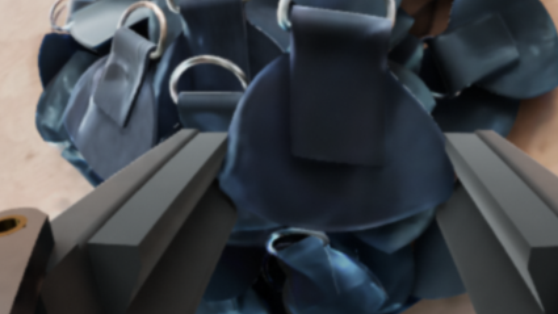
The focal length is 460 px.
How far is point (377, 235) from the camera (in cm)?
16.2
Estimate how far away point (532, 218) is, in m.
0.060
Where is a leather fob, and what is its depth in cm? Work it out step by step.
Position in the image: (306, 124)
Endpoints: (277, 12), (356, 229)
Apparent size = sqrt((356 - 277)^2 + (229 - 12)^2) = 231 px
True size: about 5.3 cm
Depth = focal length * true size / apparent size = 460 * 5.3 / 231 = 10.6 cm
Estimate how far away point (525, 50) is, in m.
0.157
